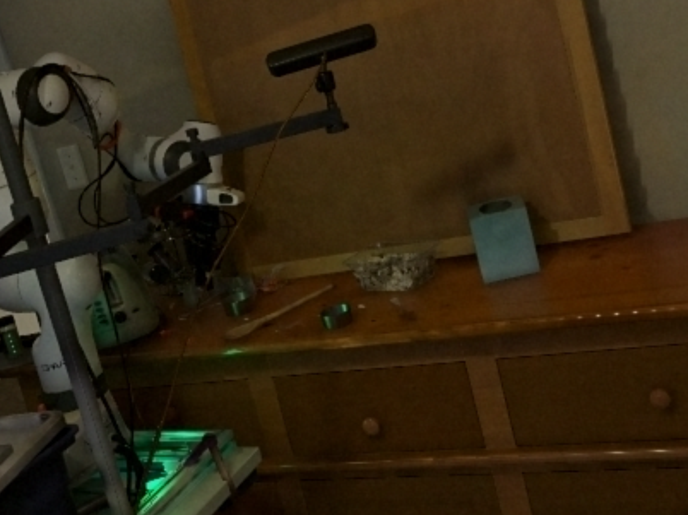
Q: distance from camera to point column 548, row 101?
1) 13 feet
2) 7 feet
3) 25 feet
A: 2
Q: Give me the direct distance from point column 65, row 344 to point column 567, row 373.
1) 3 feet
2) 5 feet
3) 2 feet
4) 10 feet
A: 1
Q: How much distance separates the camera from the cabinet drawer at column 442, row 389?
1) 7 feet
2) 21 feet
3) 39 feet
4) 12 feet
A: 1
